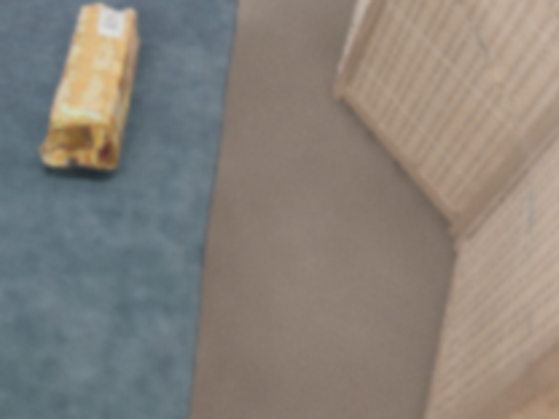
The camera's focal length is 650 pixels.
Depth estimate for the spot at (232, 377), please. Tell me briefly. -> Somewhere near 1.27m.
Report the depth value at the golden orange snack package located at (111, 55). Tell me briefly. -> Somewhere near 0.59m.
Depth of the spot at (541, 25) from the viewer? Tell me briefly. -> Estimated at 1.30m.
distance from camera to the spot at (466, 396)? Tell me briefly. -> Roughly 1.15m from the viewpoint.
